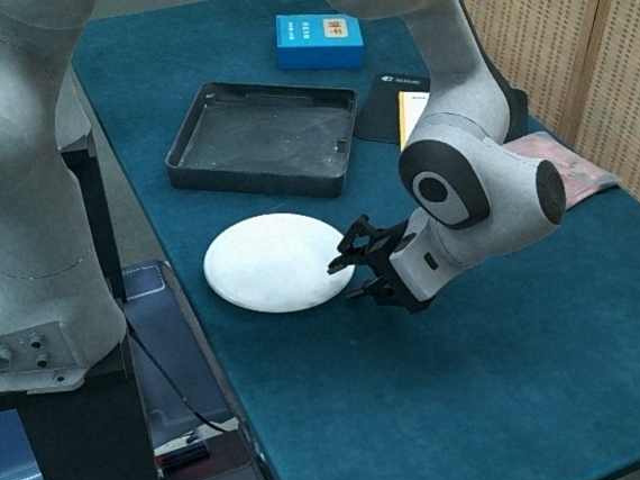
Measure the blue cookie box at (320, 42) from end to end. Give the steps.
Real size: about 16.4 cm
Endpoints: (277, 42), (362, 42)
Apparent size = 362 - 277 = 85 px
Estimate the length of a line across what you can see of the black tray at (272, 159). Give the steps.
Real size: about 28.4 cm
Endpoints: (177, 133), (350, 144)
Apparent size = sqrt((350 - 177)^2 + (144 - 133)^2) = 173 px
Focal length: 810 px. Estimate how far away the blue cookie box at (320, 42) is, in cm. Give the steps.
Distance = focal length * real size / apparent size = 810 * 16.4 / 85 = 156.3 cm
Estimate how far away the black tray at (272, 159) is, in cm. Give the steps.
Distance = focal length * real size / apparent size = 810 * 28.4 / 173 = 133.0 cm
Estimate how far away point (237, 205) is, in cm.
124.8
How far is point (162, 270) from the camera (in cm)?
164.5
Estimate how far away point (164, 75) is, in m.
1.55
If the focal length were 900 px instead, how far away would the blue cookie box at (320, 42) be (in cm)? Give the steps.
Distance = focal length * real size / apparent size = 900 * 16.4 / 85 = 173.6 cm
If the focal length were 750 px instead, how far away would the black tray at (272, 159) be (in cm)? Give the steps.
Distance = focal length * real size / apparent size = 750 * 28.4 / 173 = 123.1 cm
